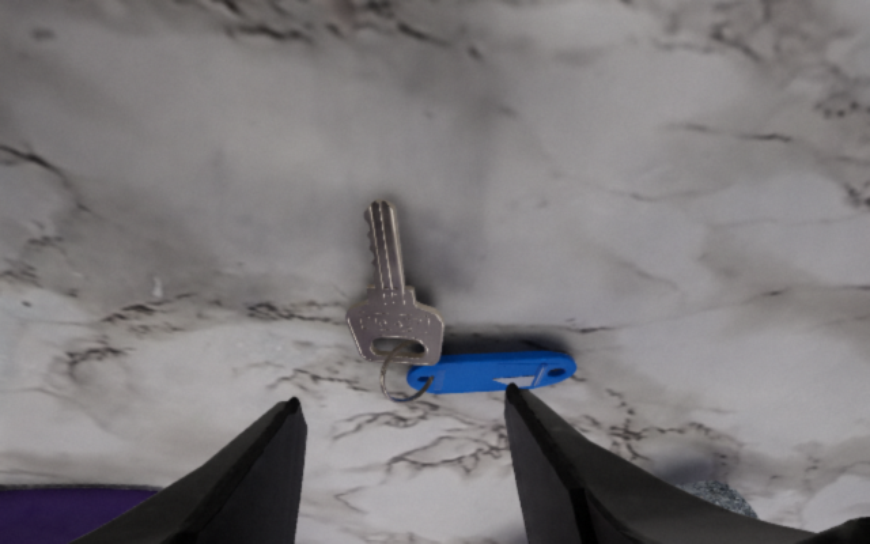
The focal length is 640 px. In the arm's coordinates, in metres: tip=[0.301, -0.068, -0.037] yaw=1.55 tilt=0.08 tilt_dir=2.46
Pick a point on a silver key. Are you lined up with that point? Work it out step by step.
Silver key: at (388, 290)
Where the gripper would land: (396, 303)
Gap right in the picture: about -0.002 m
Gap up in the picture: about 0.004 m
Picture right, in the arm's axes = (cos(yaw), sin(yaw)) = (cos(1.55), sin(1.55)) = (0.021, 1.000)
Picture up, in the arm's axes = (-sin(yaw), cos(yaw)) = (-1.000, 0.021)
Move = gap right * picture right + gap up * picture up = -0.002 * (0.021, 1.000) + 0.004 * (-1.000, 0.021) = (-0.004, -0.002) m
New position = tip + move = (0.301, -0.068) + (-0.004, -0.002) = (0.297, -0.070) m
Distance to move = sqrt((-0.004)^2 + (-0.002)^2) = 0.004 m
Lined up (within 0.02 m)? 0.004 < 0.02, so yes
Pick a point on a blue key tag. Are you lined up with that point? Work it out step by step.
Blue key tag: at (536, 367)
Where the gripper would land: (396, 303)
Gap right in the picture: about 0.037 m
Gap up in the picture: about -0.029 m
Picture right, in the arm's axes = (cos(yaw), sin(yaw)) = (cos(1.55), sin(1.55)) = (0.021, 1.000)
Picture up, in the arm's axes = (-sin(yaw), cos(yaw)) = (-1.000, 0.021)
Move = gap right * picture right + gap up * picture up = 0.037 * (0.021, 1.000) + (-0.029) * (-1.000, 0.021) = (0.030, 0.036) m
New position = tip + move = (0.301, -0.068) + (0.030, 0.036) = (0.331, -0.032) m
Distance to move = sqrt(0.030^2 + 0.036^2) = 0.047 m
Lined up (within 0.02 m)? 0.047 >= 0.02, so no
